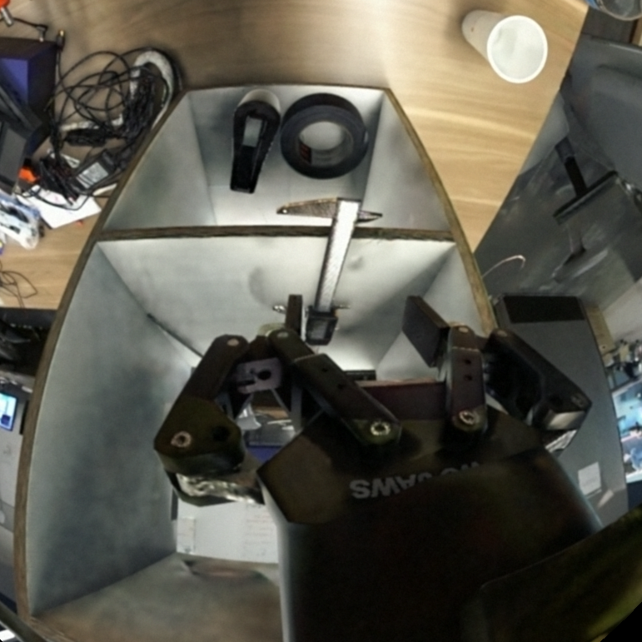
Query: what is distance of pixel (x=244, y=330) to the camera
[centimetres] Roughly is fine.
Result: ~35 centimeters
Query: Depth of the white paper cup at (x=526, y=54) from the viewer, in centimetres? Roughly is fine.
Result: ~24 centimeters
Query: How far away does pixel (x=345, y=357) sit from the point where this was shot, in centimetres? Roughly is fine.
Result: ~44 centimeters
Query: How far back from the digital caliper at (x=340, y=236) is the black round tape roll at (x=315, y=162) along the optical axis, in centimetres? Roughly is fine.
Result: ~22 centimeters
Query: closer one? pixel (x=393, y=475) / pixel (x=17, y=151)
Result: Pixel (x=393, y=475)
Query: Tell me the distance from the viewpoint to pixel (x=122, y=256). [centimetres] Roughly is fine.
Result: ~23 centimeters
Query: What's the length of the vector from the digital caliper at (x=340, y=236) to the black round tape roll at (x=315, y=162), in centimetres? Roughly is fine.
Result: ~28 centimeters
